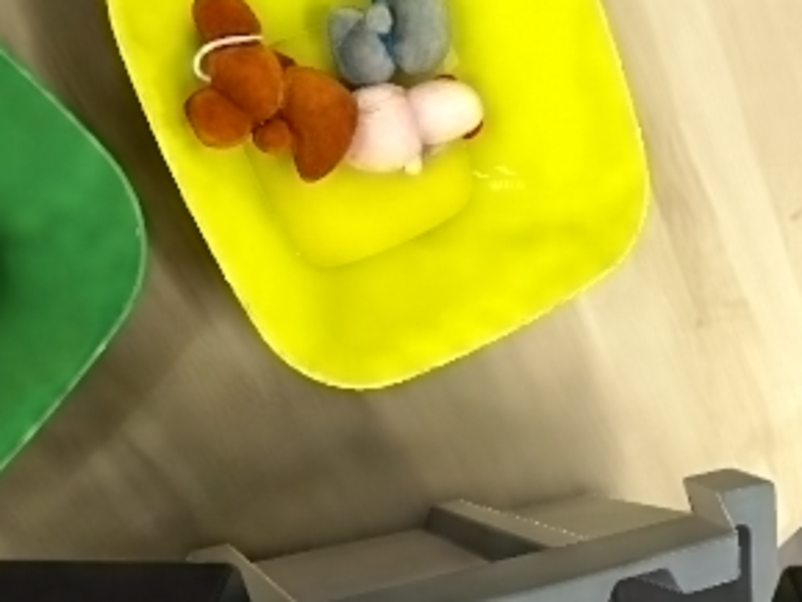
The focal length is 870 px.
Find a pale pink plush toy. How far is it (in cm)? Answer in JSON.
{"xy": [423, 129], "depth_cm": 39.4}
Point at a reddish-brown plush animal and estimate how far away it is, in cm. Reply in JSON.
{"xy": [226, 120], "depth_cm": 33.9}
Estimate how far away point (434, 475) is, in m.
0.451
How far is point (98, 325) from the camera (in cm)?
30.4
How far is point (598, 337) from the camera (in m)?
0.494
